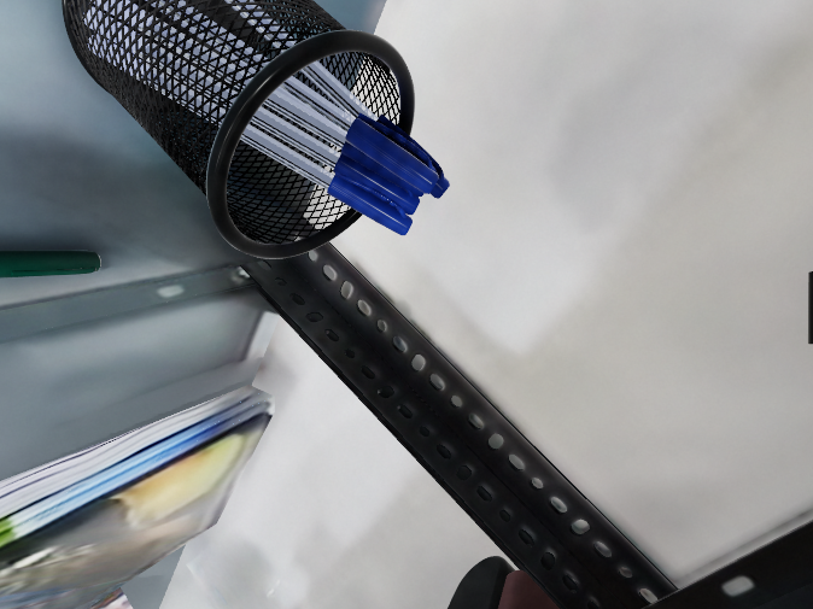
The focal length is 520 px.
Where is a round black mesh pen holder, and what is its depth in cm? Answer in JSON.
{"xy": [268, 78], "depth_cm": 15.1}
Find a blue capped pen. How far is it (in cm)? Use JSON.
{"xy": [366, 206], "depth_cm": 22.7}
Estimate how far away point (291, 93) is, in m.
0.195
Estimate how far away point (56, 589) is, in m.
0.379
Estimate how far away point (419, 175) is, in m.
0.206
